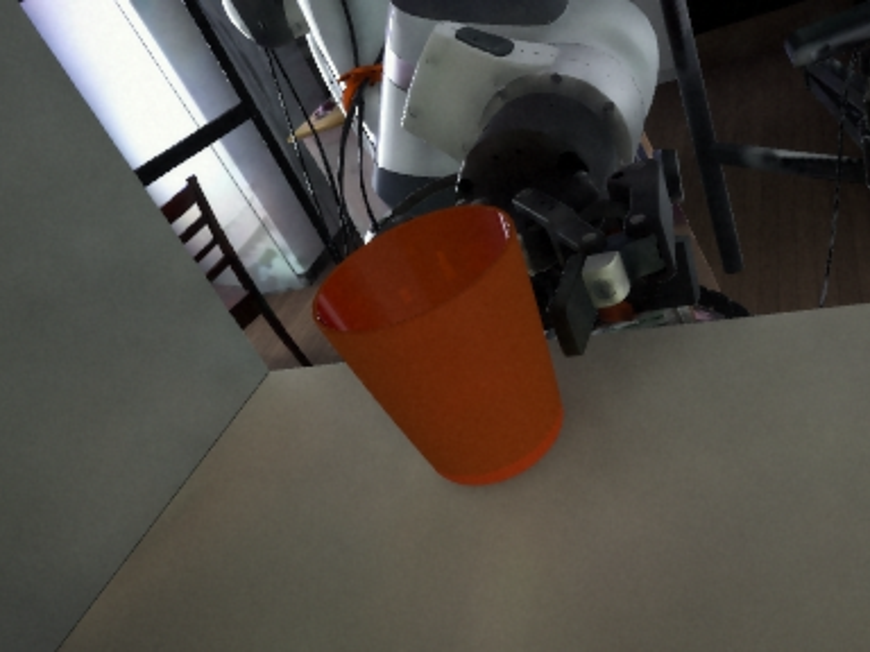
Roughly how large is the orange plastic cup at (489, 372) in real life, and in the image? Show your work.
Actual span ≈ 10.3 cm
Endpoints: (384, 233), (548, 450)
Span in pixels = sqrt((548 - 384)^2 + (450 - 233)^2) = 272 px
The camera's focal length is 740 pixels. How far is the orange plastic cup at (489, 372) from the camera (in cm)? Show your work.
Depth = focal length * actual span / span in pixels = 740 * 10.3 / 272 = 28.0 cm
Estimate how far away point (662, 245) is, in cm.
27.9
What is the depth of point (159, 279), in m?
0.365
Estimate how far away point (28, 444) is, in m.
0.300
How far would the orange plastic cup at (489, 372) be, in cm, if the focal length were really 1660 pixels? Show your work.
Depth = focal length * actual span / span in pixels = 1660 * 10.3 / 272 = 62.9 cm
